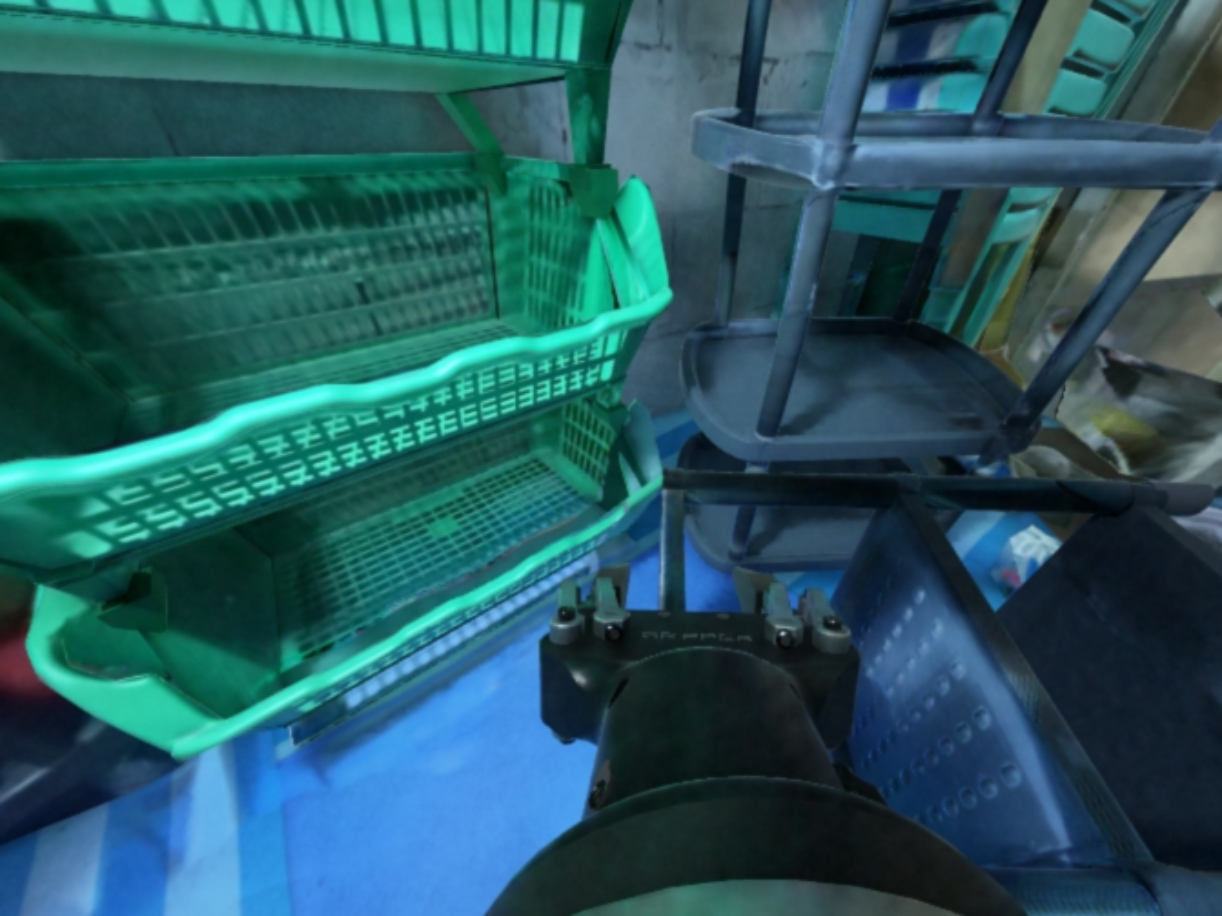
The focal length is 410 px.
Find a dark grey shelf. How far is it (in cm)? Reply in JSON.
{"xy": [873, 408], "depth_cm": 53.4}
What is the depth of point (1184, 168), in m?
0.298
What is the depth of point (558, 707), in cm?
11.4
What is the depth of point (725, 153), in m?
0.319
